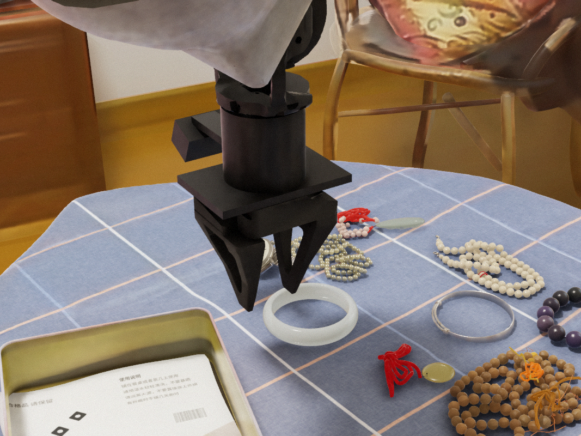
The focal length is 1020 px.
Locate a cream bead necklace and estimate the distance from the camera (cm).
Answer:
(465, 266), 87.1 cm

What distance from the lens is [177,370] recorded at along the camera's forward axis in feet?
2.482

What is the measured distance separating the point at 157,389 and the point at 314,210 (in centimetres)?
17.5

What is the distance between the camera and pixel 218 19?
1.293ft

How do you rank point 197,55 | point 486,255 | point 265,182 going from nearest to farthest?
point 197,55 < point 265,182 < point 486,255

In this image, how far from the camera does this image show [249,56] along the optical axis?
503 millimetres

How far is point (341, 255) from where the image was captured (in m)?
0.899

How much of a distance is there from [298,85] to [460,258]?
28.4 cm

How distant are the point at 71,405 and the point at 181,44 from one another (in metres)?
0.387

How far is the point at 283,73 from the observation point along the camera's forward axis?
0.628 meters

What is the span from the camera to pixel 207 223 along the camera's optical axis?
2.323ft

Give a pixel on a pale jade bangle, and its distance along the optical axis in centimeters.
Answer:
(337, 295), 82.9 centimeters

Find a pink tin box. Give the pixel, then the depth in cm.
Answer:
(31, 373), 73.7 cm

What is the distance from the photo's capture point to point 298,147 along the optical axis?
2.232ft

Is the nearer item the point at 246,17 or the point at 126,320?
the point at 246,17

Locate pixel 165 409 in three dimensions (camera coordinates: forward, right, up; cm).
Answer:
(72.0, -8.8, -13.4)

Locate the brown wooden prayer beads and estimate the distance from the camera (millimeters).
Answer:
(550,407), 703 millimeters

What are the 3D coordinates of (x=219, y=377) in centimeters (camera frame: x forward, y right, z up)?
(75.0, -5.2, -11.7)

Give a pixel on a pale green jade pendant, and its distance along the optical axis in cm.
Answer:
(417,222), 93.7 cm

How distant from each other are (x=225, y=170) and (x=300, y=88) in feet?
0.252

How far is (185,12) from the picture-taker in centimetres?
36.4

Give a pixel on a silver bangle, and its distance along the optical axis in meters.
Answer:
(445, 331), 0.796 meters

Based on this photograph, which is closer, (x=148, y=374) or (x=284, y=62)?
(x=284, y=62)
